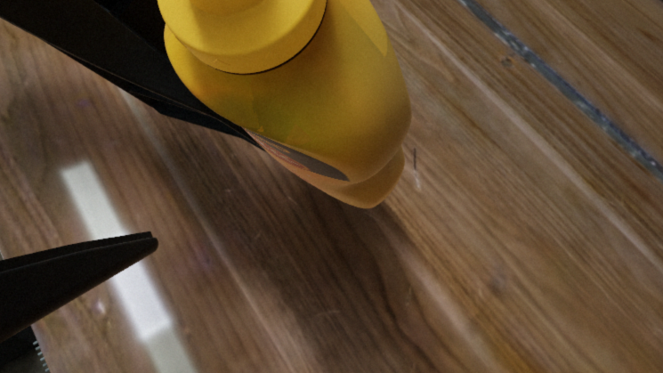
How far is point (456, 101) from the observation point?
1.259 feet

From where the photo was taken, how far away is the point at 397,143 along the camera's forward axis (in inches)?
5.65

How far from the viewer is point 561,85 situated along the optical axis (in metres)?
0.42

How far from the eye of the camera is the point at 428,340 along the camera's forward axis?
0.28 m

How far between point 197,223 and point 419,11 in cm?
31.6

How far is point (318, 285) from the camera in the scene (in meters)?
0.28

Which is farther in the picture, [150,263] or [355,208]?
[355,208]

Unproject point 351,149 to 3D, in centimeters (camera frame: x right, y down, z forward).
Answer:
(0.6, -1.1, 12.8)

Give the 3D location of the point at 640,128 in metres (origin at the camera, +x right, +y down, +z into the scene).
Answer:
(0.302, -0.057, 0.411)

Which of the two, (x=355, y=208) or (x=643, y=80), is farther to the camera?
(x=643, y=80)

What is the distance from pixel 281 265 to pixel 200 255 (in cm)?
5.3

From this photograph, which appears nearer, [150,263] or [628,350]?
[150,263]

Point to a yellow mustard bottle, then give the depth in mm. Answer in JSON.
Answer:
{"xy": [317, 135], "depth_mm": 121}

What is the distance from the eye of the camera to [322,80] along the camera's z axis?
0.373 ft

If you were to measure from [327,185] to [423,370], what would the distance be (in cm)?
15.2

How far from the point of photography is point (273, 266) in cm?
28.0

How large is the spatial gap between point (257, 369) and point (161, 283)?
80 mm

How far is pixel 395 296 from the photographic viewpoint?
11.23 inches
